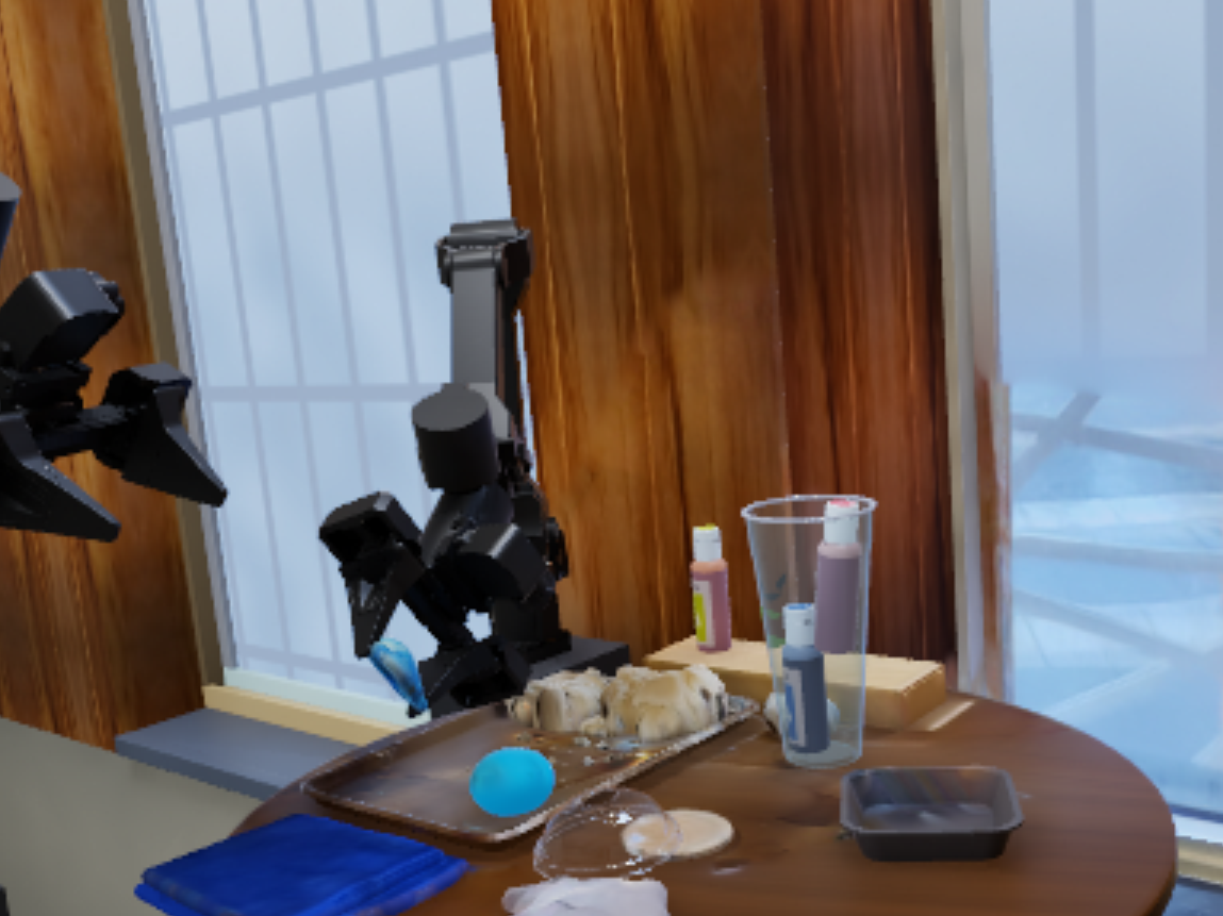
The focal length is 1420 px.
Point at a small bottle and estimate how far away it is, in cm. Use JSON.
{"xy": [716, 617], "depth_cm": 118.1}
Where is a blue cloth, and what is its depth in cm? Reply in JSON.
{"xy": [250, 885], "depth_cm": 83.9}
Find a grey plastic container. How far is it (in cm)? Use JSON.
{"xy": [908, 825], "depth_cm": 87.7}
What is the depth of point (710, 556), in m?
1.175
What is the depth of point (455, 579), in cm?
101.0
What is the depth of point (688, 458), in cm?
136.6
